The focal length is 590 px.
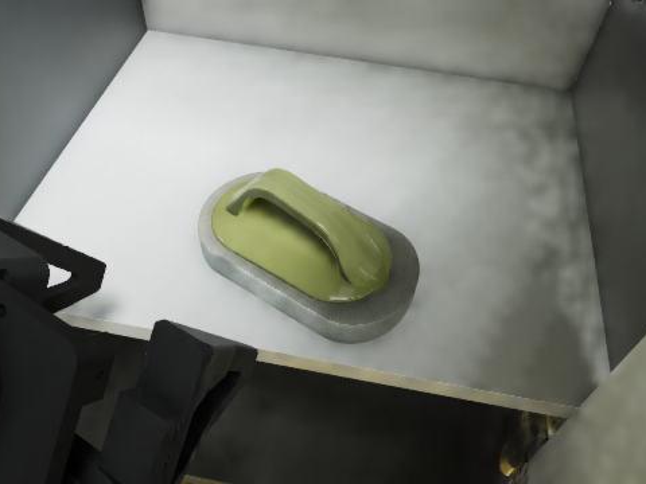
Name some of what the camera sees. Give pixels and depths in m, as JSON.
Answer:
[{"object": "green scrubber", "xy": [333, 287], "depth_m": 0.318}]

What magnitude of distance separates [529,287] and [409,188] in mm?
105

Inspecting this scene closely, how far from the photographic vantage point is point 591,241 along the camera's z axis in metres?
0.38

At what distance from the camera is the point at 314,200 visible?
12.50 inches

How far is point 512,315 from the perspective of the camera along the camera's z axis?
0.34 metres

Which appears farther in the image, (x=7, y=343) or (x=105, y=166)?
(x=105, y=166)

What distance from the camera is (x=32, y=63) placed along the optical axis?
14.48 inches

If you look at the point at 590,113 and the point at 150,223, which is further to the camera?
the point at 590,113

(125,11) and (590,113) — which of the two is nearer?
(590,113)

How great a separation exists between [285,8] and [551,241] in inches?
10.99

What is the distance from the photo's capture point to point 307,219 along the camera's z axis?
312 millimetres

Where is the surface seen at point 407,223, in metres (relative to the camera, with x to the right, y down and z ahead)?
(0.056, -0.012, 0.386)

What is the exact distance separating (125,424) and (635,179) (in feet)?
0.99

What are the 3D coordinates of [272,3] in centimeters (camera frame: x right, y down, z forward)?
(-4.1, -19.5, 47.7)

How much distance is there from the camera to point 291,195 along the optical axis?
0.32 meters

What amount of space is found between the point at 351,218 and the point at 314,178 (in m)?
0.10

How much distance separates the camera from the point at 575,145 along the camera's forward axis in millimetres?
444

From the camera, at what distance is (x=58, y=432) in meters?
0.15
